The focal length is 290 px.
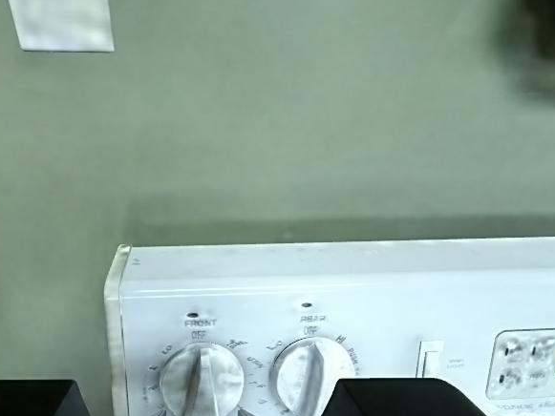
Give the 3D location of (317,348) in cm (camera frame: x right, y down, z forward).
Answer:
(1.9, 8.7, 17.1)

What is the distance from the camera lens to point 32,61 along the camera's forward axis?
196mm

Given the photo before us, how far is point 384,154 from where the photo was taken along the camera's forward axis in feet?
1.060

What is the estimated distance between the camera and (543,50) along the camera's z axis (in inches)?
13.20

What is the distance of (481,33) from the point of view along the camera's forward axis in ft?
1.023

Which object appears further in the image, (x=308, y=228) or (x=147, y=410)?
(x=308, y=228)

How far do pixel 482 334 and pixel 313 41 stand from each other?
245mm

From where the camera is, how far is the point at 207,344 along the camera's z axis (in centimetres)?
15.7

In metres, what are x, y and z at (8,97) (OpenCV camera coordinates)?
(-0.219, -0.089, 0.195)

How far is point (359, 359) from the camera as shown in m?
0.196

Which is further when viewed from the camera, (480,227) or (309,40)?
(480,227)

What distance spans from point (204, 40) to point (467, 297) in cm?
26.0

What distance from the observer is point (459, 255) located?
9.68 inches

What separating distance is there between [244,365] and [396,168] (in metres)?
0.245

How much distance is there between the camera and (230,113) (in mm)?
261

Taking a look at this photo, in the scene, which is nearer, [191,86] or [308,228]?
[191,86]

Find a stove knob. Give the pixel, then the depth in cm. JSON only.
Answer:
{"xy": [196, 377], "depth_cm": 14.2}

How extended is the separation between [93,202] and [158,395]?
0.612ft
